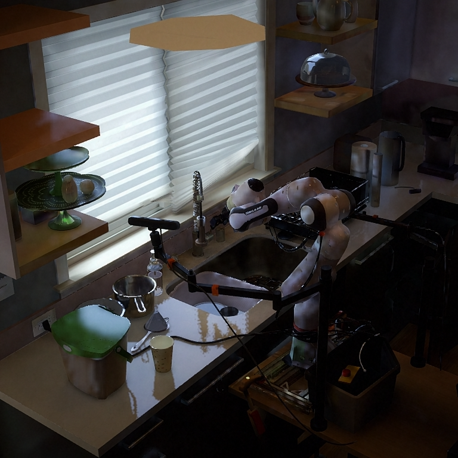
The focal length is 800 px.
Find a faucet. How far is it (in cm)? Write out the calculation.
Pixel: (200, 232)
Endpoints: (195, 171), (201, 247)
Apparent size = √((201 - 195)² + (247 - 171)²) = 76 px
True size ≈ 32.0 cm
Depth = focal length × true size / apparent size = 800 × 32.0 / 76 = 336.8 cm
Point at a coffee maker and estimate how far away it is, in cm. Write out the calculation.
Pixel: (442, 161)
Endpoints: (437, 176), (441, 108)
Apparent size = √((441 - 437)² + (176 - 108)²) = 68 px
True size ≈ 37.0 cm
Depth = focal length × true size / apparent size = 800 × 37.0 / 68 = 435.3 cm
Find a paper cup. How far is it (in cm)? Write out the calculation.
Pixel: (158, 346)
Endpoints: (161, 335), (161, 373)
Apparent size = 373 - 335 = 38 px
True size ≈ 13.4 cm
Depth = focal length × true size / apparent size = 800 × 13.4 / 38 = 282.1 cm
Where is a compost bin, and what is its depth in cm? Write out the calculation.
Pixel: (83, 352)
Endpoints: (83, 307), (113, 392)
Apparent size = √((113 - 83)² + (392 - 307)²) = 90 px
True size ≈ 31.3 cm
Depth = focal length × true size / apparent size = 800 × 31.3 / 90 = 278.2 cm
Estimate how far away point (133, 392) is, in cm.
276.3
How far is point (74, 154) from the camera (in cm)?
267.6
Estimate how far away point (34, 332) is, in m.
3.037
